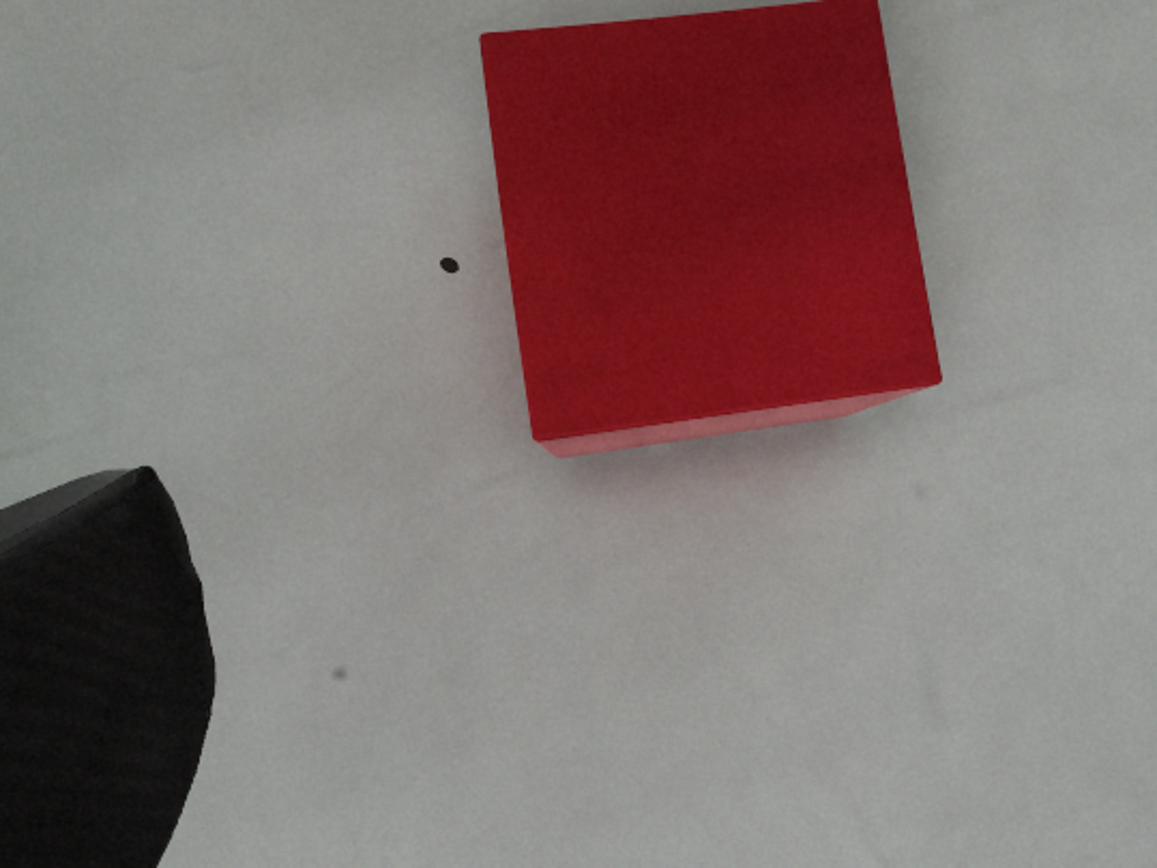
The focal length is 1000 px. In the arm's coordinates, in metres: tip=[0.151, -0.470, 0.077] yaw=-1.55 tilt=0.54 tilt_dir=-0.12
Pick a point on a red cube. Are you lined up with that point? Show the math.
Red cube: pixel (765, 172)
Spot straight below the gripper: (689, 534)
Gap right in the picture: about 0.006 m
Gap up in the picture: about 0.045 m
Picture right, in the arm's axes = (cos(yaw), sin(yaw)) = (cos(-1.55), sin(-1.55)) = (0.021, -1.000)
Picture up, in the arm's axes = (-sin(yaw), cos(yaw)) = (1.000, 0.021)
Move = gap right * picture right + gap up * picture up = 0.006 * (0.021, -1.000) + 0.045 * (1.000, 0.021) = (0.045, -0.005) m
Goal = tip + move = (0.151, -0.470) + (0.045, -0.005) = (0.196, -0.475) m
Length of the move = sqrt(0.045^2 + (-0.005)^2) = 0.045 m
Lined up (within 0.02 m)? 0.045 >= 0.02, so no
